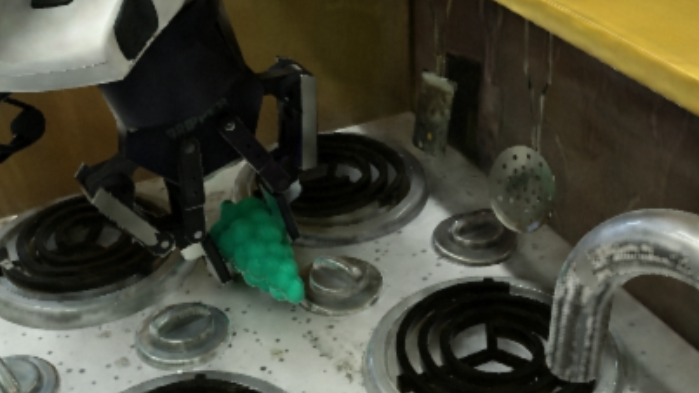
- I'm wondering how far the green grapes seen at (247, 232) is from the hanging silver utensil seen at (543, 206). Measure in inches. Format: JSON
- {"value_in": 6.6}
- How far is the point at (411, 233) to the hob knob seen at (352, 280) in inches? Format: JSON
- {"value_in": 3.0}
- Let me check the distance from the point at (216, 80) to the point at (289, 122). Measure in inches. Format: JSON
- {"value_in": 3.2}
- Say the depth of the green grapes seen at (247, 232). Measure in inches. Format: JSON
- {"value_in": 21.0}
